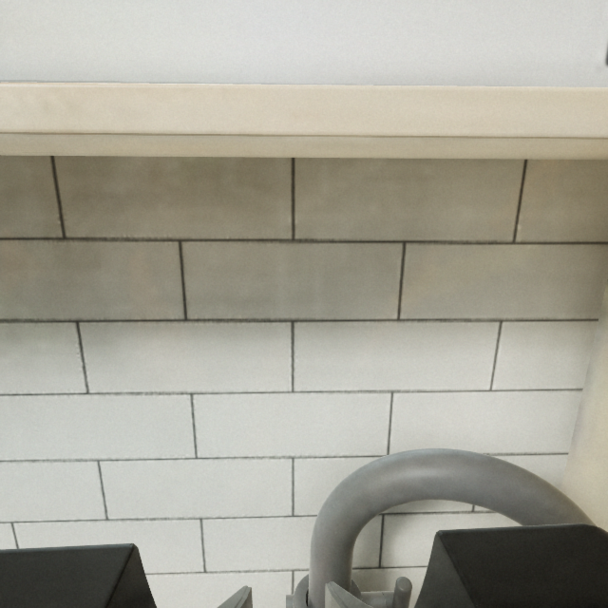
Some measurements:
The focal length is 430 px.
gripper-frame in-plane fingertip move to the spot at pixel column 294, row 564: right: 4mm, down: 81mm
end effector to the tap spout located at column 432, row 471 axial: 34mm
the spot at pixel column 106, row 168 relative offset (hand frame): left: 72mm, up: 131mm, forward: 87mm
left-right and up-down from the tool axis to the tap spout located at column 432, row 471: right: 57mm, up: 18mm
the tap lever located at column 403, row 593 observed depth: 205mm
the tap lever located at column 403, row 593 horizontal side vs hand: right
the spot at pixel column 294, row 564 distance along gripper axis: 83mm
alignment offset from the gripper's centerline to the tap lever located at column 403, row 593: right: 55mm, down: 61mm
